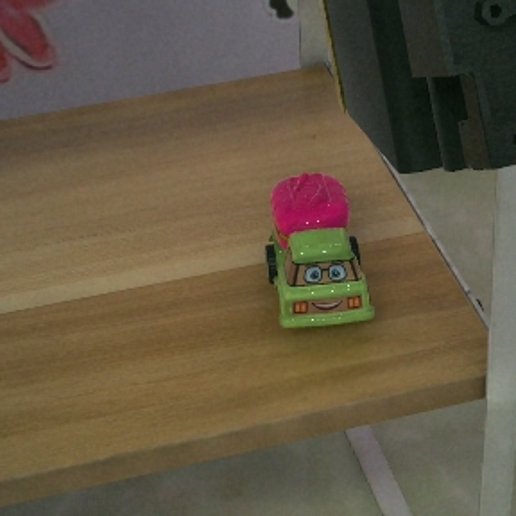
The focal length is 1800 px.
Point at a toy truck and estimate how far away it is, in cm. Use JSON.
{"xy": [325, 264], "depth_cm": 57.9}
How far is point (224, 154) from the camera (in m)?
0.674
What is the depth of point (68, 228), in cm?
63.8
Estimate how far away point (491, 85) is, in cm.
31.5
